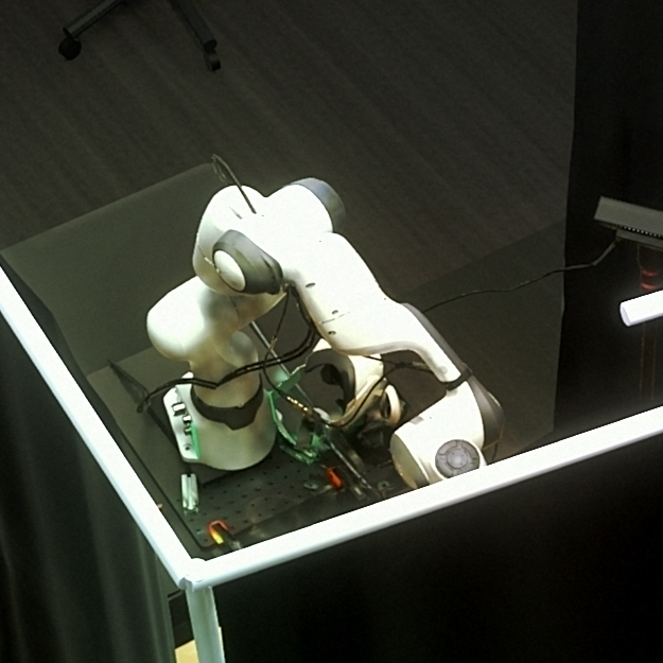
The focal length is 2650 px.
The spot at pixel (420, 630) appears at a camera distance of 300 cm.
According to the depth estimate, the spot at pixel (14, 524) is 367 cm from the camera.
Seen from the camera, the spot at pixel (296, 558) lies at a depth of 281 cm.
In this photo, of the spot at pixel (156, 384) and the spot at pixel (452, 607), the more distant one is the spot at pixel (156, 384).
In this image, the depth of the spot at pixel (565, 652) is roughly 319 cm.
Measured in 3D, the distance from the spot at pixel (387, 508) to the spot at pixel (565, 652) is 51 cm.
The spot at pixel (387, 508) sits 278 cm from the camera.
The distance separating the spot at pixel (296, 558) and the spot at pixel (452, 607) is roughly 27 cm.
